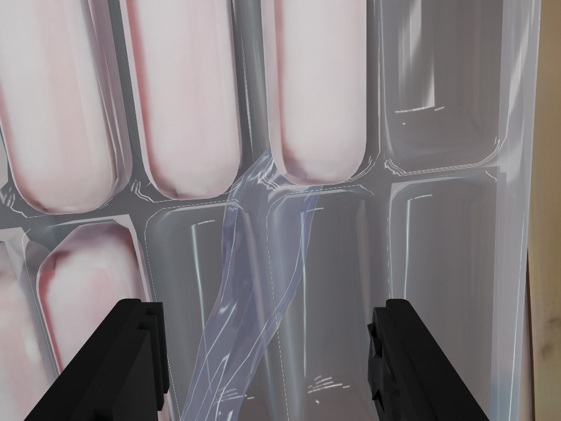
1. Is the camera closer to the white rounded bar at pixel 170,88 than to the crumpled plastic bag at pixel 218,394? (Y/N)
Y
2. Report the point-to-point distance between the white rounded bar at pixel 170,88 and the crumpled plastic bag at pixel 218,394. No need to be exact.
11 cm
3. So how far away from us is the spot at pixel 72,32 in this picture? No need to be exact.
13 cm
4. Report the depth value at the spot at pixel 49,46. No need to be exact.
13 cm
5. What is the distance between the camera and the spot at pixel 212,175? No need to be exact.
14 cm
6. How far off is the spot at pixel 274,0 from whoever took this picture? No need to be exact.
13 cm
7. Looking at this photo, what's the depth of the spot at pixel 217,117? No need to be exact.
14 cm
8. What's the as-the-crow-flies distance from the spot at pixel 70,180 to the spot at pixel 274,0? No need to be exact.
8 cm
